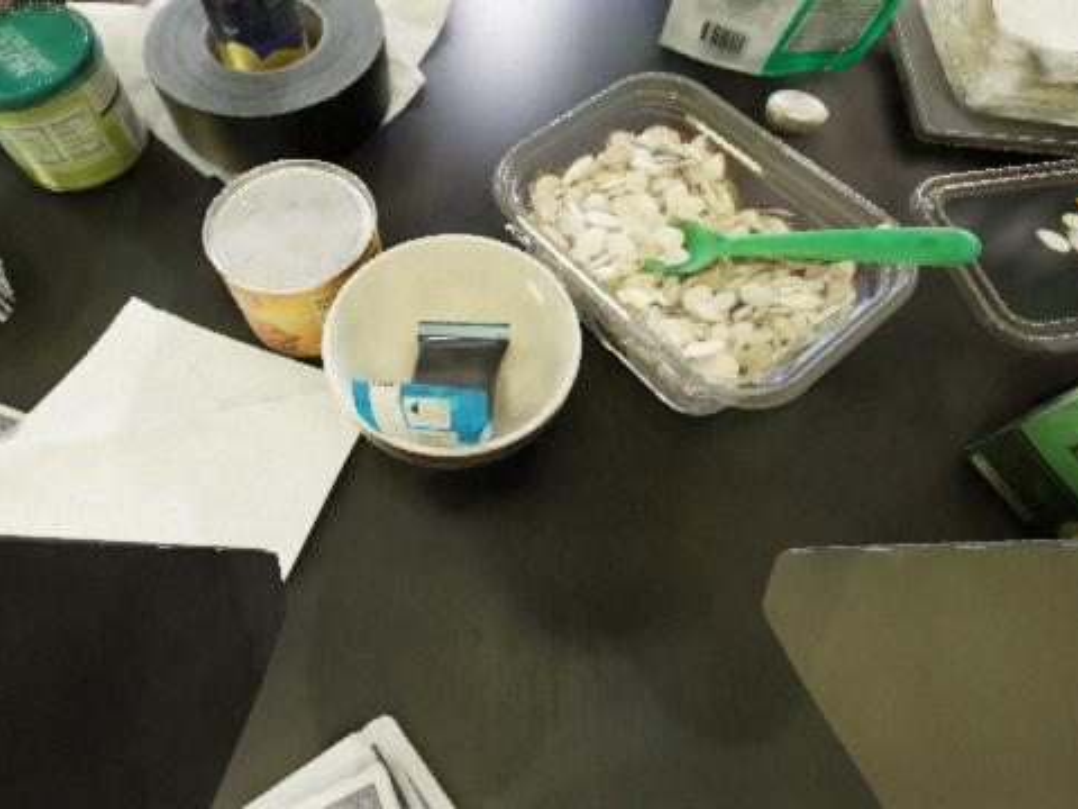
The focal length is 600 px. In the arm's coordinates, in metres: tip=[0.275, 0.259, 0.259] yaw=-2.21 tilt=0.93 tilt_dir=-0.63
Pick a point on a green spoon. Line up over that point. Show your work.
Green spoon: at (924, 248)
Spot straight below the gripper: (487, 655)
Offset right in the picture ≈ 0.201 m
Offset up in the picture ≈ 0.168 m
Picture right, in the arm's axes = (cos(yaw), sin(yaw)) = (cos(-2.21), sin(-2.21)) = (-0.597, -0.803)
Picture up, in the arm's axes = (-sin(yaw), cos(yaw)) = (0.803, -0.597)
Move = offset right × picture right + offset up × picture up = 0.201 × (-0.597, -0.803) + 0.168 × (0.803, -0.597) = (0.015, -0.262) m
Goal = tip + move = (0.275, 0.259) + (0.015, -0.262) = (0.290, -0.003) m
Length of the move = √(0.015² + (-0.262)²) = 0.262 m
Already lined up (within 0.02 m)? 0.262 ≥ 0.02, so no
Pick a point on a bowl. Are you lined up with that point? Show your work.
Bowl: at (540, 306)
Spot straight below the gripper: (487, 655)
Offset right in the picture ≈ 0.027 m
Offset up in the picture ≈ 0.155 m
Picture right, in the arm's axes = (cos(yaw), sin(yaw)) = (cos(-2.21), sin(-2.21)) = (-0.597, -0.803)
Picture up, in the arm's axes = (-sin(yaw), cos(yaw)) = (0.803, -0.597)
Move = offset right × picture right + offset up × picture up = 0.027 × (-0.597, -0.803) + 0.155 × (0.803, -0.597) = (0.108, -0.114) m
Goal = tip + move = (0.275, 0.259) + (0.108, -0.114) = (0.383, 0.145) m
Length of the move = √(0.108² + (-0.114)²) = 0.157 m
Lined up (within 0.02 m)? 0.157 ≥ 0.02, so no
